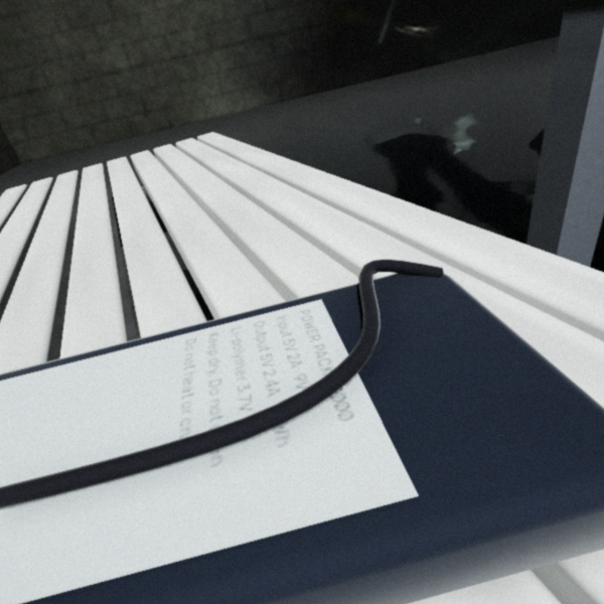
(1) How far is point (109, 526) from me, looking through this camera?
Solution: From the viewpoint of this photo, point (109, 526) is 6.6 centimetres away.
(2) How far is the dark rectangular slab @ (188, 451) from me, looking through this camera?
Solution: From the viewpoint of this photo, the dark rectangular slab @ (188, 451) is 7.1 centimetres away.
(3) How far is point (196, 388) from me, looking through this camera?
Solution: From the viewpoint of this photo, point (196, 388) is 9.1 centimetres away.
(4) How far is point (37, 594) from me, looking through this camera?
Solution: From the viewpoint of this photo, point (37, 594) is 5.9 centimetres away.
(5) How far is point (472, 392) from me, looking through this camera?
Solution: From the viewpoint of this photo, point (472, 392) is 8.0 centimetres away.
(6) How far is point (558, 117) from me, looking through this camera?
Solution: From the viewpoint of this photo, point (558, 117) is 36.5 centimetres away.
(7) Find the real distance, not the image one, between the dark rectangular slab @ (188, 451) and point (37, 594).
Solution: The vector from the dark rectangular slab @ (188, 451) to point (37, 594) has a length of 2.9 centimetres.
